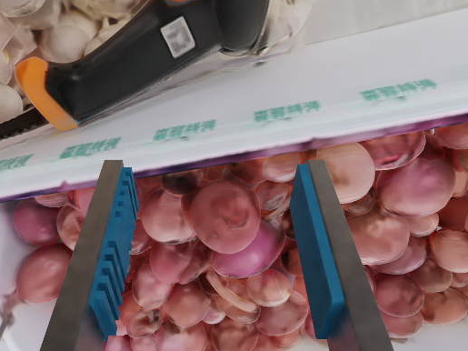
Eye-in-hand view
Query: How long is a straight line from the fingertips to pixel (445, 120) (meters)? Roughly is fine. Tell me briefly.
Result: The Euclidean distance from the gripper fingertips to pixel (445, 120) is 0.11 m.
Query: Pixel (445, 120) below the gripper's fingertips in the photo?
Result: No.
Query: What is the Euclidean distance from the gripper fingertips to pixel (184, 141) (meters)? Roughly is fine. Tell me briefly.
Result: The gap between the jaw tips and pixel (184, 141) is about 0.06 m.
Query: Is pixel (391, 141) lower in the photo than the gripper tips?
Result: No.
